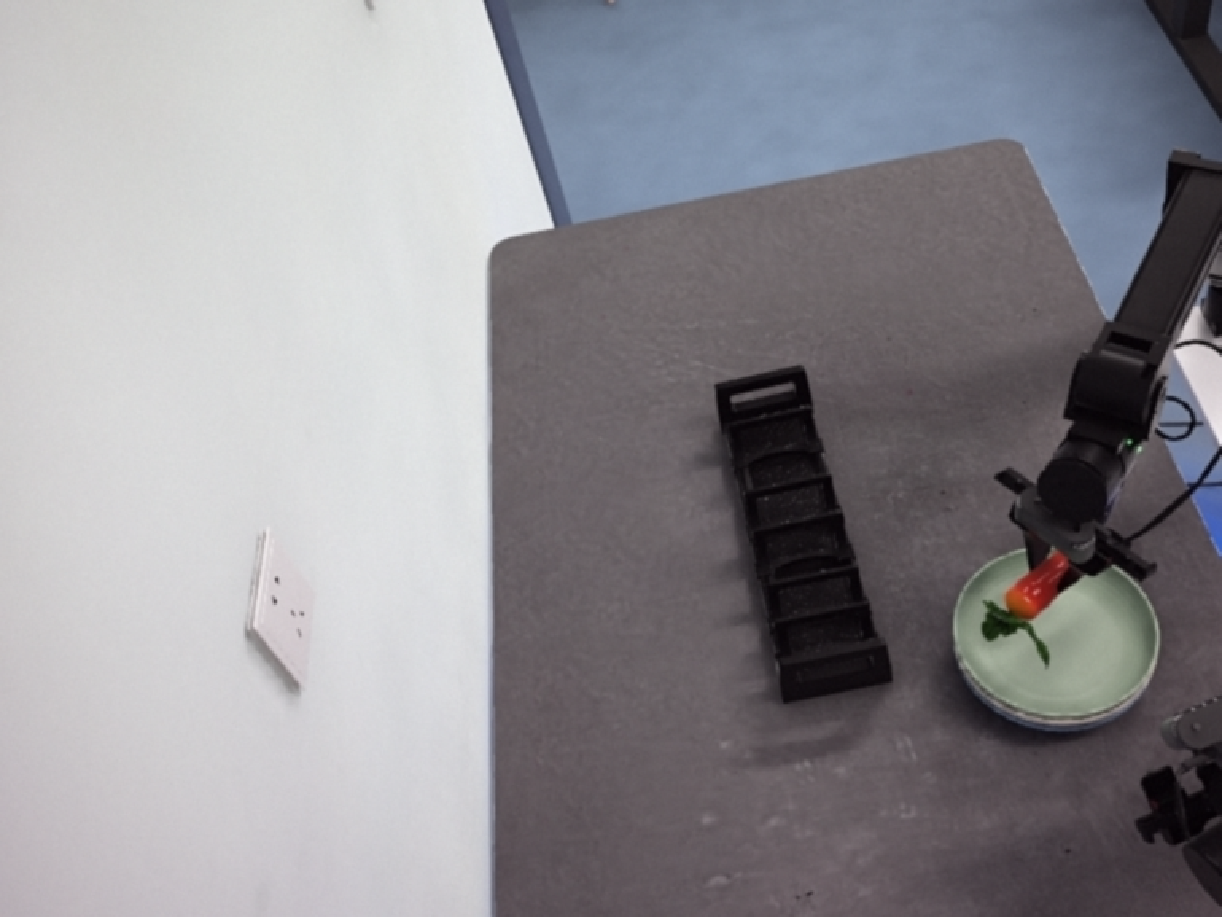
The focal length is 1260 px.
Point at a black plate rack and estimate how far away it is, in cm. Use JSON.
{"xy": [823, 663], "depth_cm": 129.6}
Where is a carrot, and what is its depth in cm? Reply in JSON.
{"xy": [1023, 591], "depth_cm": 124.3}
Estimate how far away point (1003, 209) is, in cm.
175.8
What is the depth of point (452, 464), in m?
1.48
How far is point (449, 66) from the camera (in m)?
1.92
